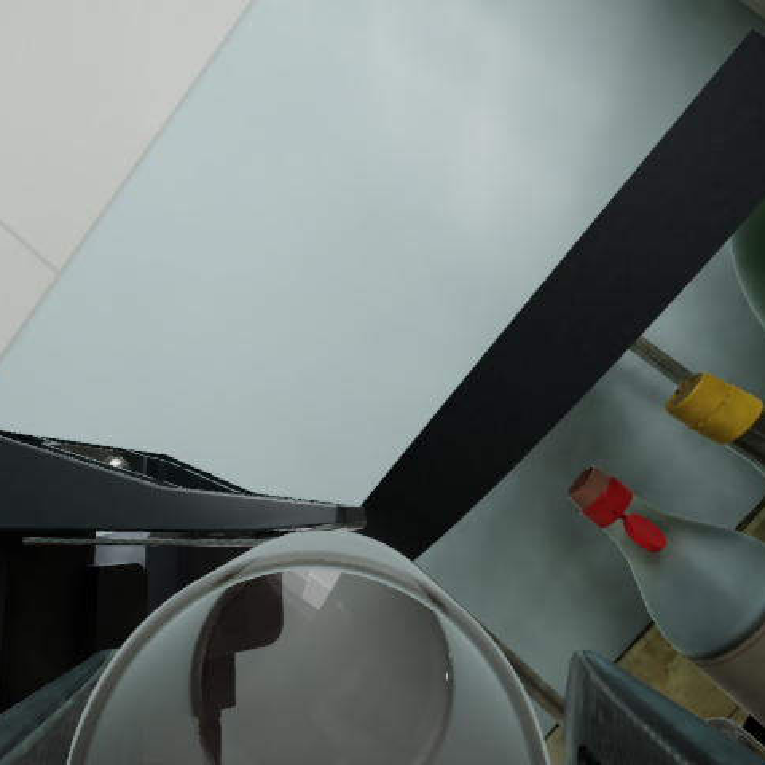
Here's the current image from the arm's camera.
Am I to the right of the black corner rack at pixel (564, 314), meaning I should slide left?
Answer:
no
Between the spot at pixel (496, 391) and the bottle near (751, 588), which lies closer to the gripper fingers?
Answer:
the spot at pixel (496, 391)
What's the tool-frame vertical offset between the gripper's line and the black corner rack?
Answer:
up: 1.8 cm
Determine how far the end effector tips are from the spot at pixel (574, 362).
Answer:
around 22.2 cm
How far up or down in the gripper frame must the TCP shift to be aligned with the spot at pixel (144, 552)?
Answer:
down: 4.9 cm
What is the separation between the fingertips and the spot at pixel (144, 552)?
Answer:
around 14.3 cm
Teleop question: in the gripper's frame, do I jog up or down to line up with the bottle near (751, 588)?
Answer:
down
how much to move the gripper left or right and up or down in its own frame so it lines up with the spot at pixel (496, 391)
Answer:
right: 7.3 cm, then down: 2.1 cm
